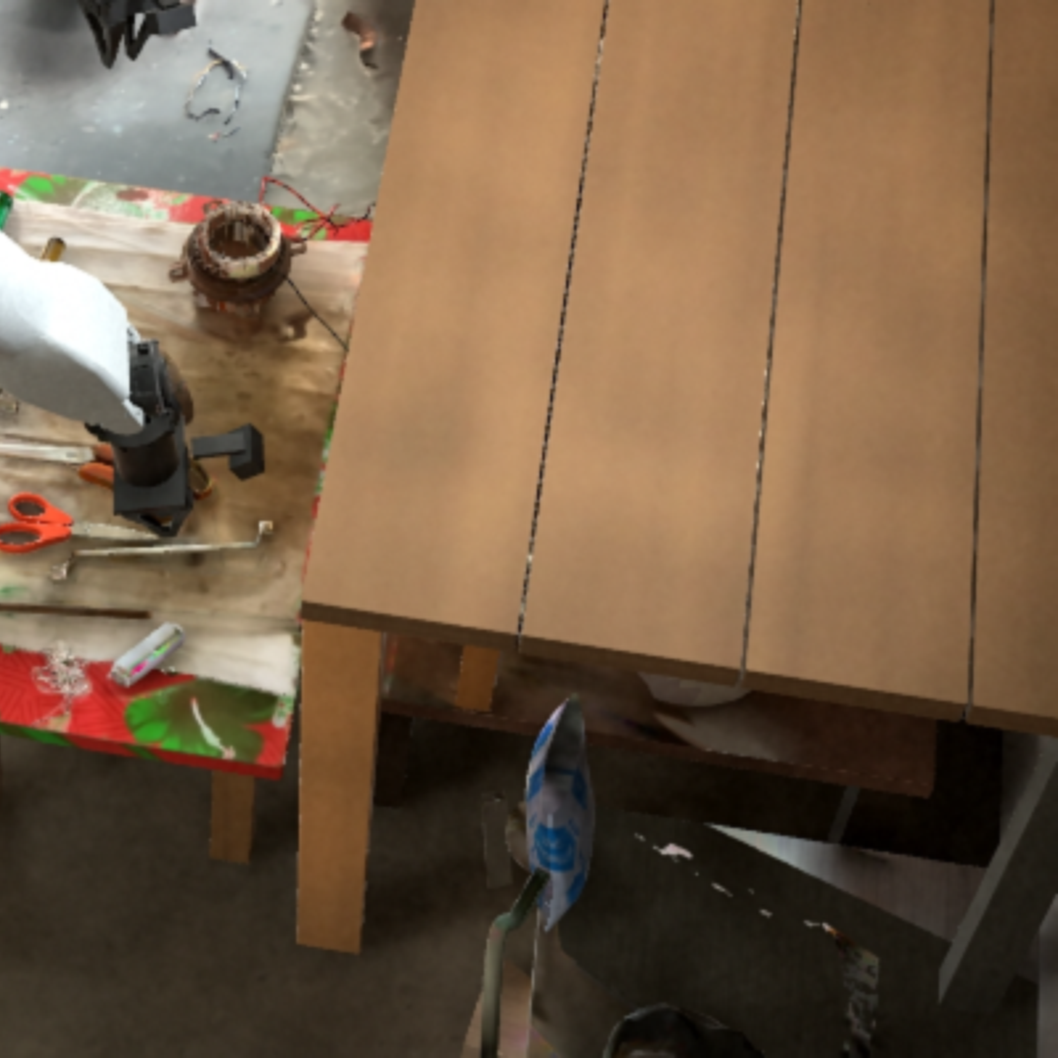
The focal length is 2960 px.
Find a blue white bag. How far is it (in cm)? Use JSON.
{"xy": [569, 855], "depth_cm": 262.9}
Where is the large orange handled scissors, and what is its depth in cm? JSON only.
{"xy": [75, 458], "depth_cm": 284.4}
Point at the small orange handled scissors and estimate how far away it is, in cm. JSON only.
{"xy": [62, 530], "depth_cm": 279.1}
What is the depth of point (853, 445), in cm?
230.3
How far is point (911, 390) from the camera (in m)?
2.336
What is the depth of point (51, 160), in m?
3.499
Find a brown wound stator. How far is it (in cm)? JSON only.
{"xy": [234, 286], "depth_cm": 291.1}
